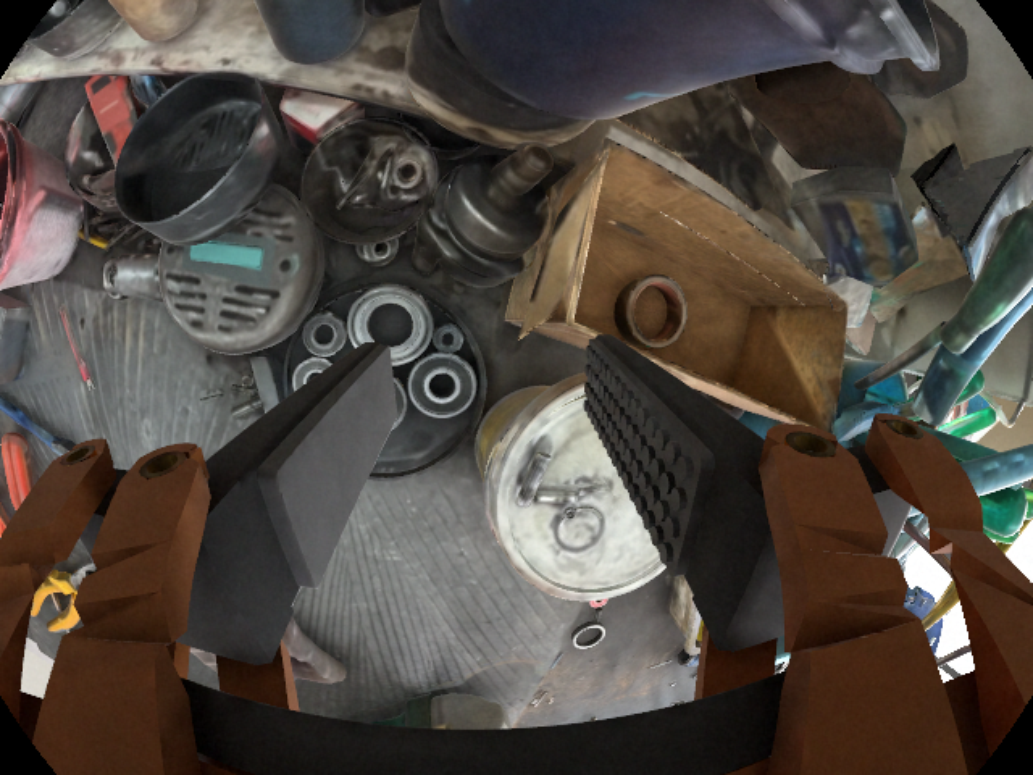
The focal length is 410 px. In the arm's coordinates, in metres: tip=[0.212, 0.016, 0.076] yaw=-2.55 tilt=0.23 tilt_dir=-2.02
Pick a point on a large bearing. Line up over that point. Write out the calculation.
Large bearing: pixel (359, 320)
Spot straight below the gripper: (444, 331)
Gap right in the image ≈ -0.050 m
Gap up in the image ≈ 0.010 m
Image right, in the arm's axes = (cos(yaw), sin(yaw)) = (cos(-2.55), sin(-2.55)) = (-0.830, -0.558)
Image up, in the arm's axes = (-sin(yaw), cos(yaw)) = (0.558, -0.830)
Move = gap right × image right + gap up × image up = -0.050 × (-0.830, -0.558) + 0.010 × (0.558, -0.830) = (0.047, 0.020) m
Goal = tip + move = (0.212, 0.016) + (0.047, 0.020) = (0.259, 0.036) m
Length of the move = √(0.047² + 0.020²) = 0.051 m
Lined up before moving (within 0.02 m)? 0.051 ≥ 0.02, so no
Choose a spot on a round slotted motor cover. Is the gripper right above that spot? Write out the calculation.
Round slotted motor cover: pixel (223, 289)
Spot straight below the gripper: (444, 331)
Gap right in the image ≈ -0.124 m
Gap up in the image ≈ 0.035 m
Image right, in the arm's axes = (cos(yaw), sin(yaw)) = (cos(-2.55), sin(-2.55)) = (-0.830, -0.558)
Image up, in the arm's axes = (-sin(yaw), cos(yaw)) = (0.558, -0.830)
Move = gap right × image right + gap up × image up = -0.124 × (-0.830, -0.558) + 0.035 × (0.558, -0.830) = (0.122, 0.040) m
Goal = tip + move = (0.212, 0.016) + (0.122, 0.040) = (0.334, 0.056) m
Length of the move = √(0.122² + 0.040²) = 0.128 m
Lined up (within 0.02 m)? 0.128 ≥ 0.02, so no
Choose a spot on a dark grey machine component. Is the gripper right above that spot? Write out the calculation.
Dark grey machine component: pixel (493, 231)
Spot straight below the gripper: (444, 331)
Gap right in the image ≈ 0.023 m
Gap up in the image ≈ 0.053 m
Image right, in the arm's axes = (cos(yaw), sin(yaw)) = (cos(-2.55), sin(-2.55)) = (-0.830, -0.558)
Image up, in the arm's axes = (-sin(yaw), cos(yaw)) = (0.558, -0.830)
Move = gap right × image right + gap up × image up = 0.023 × (-0.830, -0.558) + 0.053 × (0.558, -0.830) = (0.010, -0.057) m
Goal = tip + move = (0.212, 0.016) + (0.010, -0.057) = (0.222, -0.041) m
Length of the move = √(0.010² + (-0.057)²) = 0.058 m
Lined up (within 0.02 m)? 0.058 ≥ 0.02, so no
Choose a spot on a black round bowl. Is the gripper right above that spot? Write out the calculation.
Black round bowl: pixel (191, 154)
Spot straight below the gripper: (444, 331)
Gap right in the image ≈ -0.155 m
Gap up in the image ≈ 0.122 m
Image right, in the arm's axes = (cos(yaw), sin(yaw)) = (cos(-2.55), sin(-2.55)) = (-0.830, -0.558)
Image up, in the arm's axes = (-sin(yaw), cos(yaw)) = (0.558, -0.830)
Move = gap right × image right + gap up × image up = -0.155 × (-0.830, -0.558) + 0.122 × (0.558, -0.830) = (0.197, -0.015) m
Goal = tip + move = (0.212, 0.016) + (0.197, -0.015) = (0.409, 0.001) m
Length of the move = √(0.197² + (-0.015)²) = 0.198 m
Lined up (within 0.02 m)? 0.198 ≥ 0.02, so no
